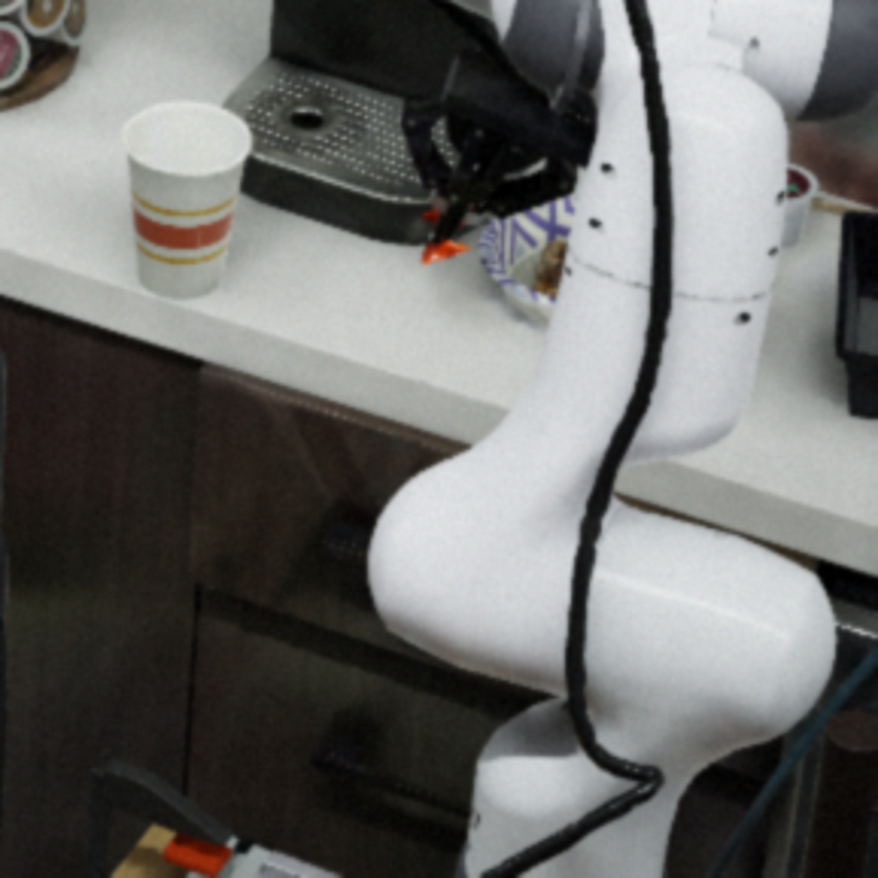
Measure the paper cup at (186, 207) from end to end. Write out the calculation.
Physical span ≈ 13.4 cm
Opposite edges: (186, 104), (186, 300)
Span in the image = 300 - 104 = 196 px
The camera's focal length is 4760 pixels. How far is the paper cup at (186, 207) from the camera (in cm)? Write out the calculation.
Depth = focal length * physical span / span in the image = 4760 * 13.4 / 196 = 325.4 cm
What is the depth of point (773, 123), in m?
2.476
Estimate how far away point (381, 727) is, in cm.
338.2
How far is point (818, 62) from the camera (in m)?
2.525
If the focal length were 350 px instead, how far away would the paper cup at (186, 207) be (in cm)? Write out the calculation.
Depth = focal length * physical span / span in the image = 350 * 13.4 / 196 = 23.9 cm
